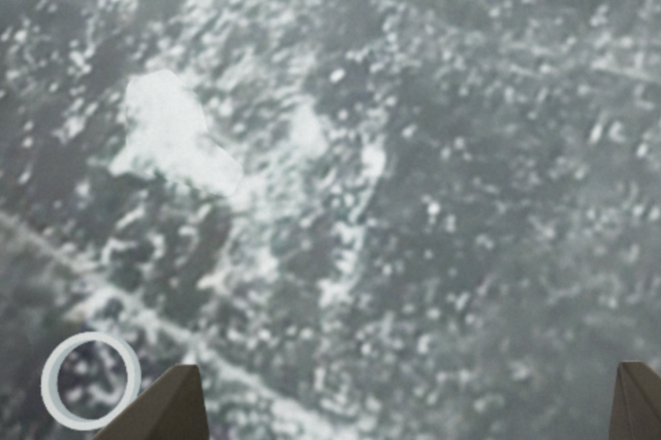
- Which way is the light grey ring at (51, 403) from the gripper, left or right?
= left
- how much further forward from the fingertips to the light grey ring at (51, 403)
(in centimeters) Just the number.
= 4.2
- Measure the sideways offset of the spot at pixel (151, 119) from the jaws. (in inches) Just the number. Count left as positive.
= 2.1
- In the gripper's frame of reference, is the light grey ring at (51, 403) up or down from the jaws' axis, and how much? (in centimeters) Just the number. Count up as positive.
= -4.4
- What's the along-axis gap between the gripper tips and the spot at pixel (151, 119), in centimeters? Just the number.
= 8.1
